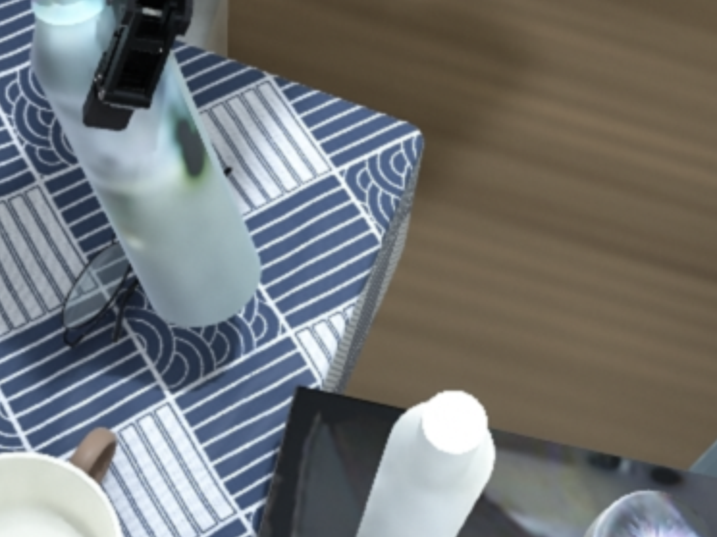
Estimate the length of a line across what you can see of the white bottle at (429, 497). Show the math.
True span: about 4.0 cm
Edge pixels: (377, 472), (466, 516)
Span in the image = sqrt((466 - 377)^2 + (516 - 472)^2) = 99 px
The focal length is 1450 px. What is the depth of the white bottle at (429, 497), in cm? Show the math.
Depth = focal length * true span / span in the image = 1450 * 4.0 / 99 = 58.6 cm
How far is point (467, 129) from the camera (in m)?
1.785
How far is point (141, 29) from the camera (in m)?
0.563
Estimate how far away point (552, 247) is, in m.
1.729
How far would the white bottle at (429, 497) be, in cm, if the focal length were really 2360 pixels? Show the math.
Depth = focal length * true span / span in the image = 2360 * 4.0 / 99 = 95.4 cm
